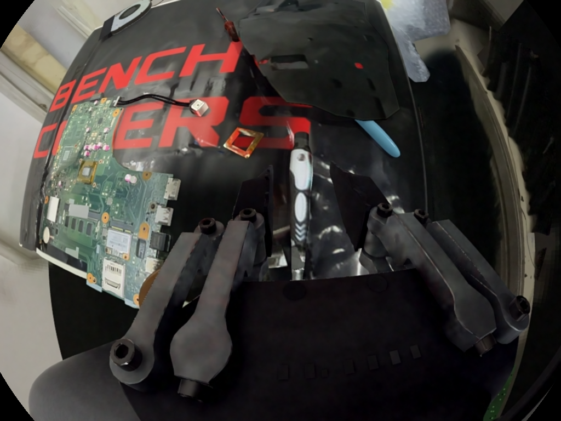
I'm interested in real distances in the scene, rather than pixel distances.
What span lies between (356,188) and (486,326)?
0.069m

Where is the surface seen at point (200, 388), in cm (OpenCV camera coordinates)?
(-1.2, 2.7, 2.5)

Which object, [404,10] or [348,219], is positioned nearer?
[348,219]

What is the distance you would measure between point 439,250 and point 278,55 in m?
0.190

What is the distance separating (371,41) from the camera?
17.5 cm

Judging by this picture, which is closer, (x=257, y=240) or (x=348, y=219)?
(x=257, y=240)

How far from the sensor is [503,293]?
0.098ft

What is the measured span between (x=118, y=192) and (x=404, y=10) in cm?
47.4

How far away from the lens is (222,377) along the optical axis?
28mm

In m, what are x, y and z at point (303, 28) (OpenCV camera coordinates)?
(0.023, -0.176, 0.165)

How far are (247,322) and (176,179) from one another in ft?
0.480

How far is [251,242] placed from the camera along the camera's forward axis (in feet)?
0.201

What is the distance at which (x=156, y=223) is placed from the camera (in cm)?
15.4

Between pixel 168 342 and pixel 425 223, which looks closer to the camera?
pixel 168 342

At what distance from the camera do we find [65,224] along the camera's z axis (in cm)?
15.9

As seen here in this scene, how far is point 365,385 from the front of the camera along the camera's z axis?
28 mm

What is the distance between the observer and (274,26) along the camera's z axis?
0.165 m
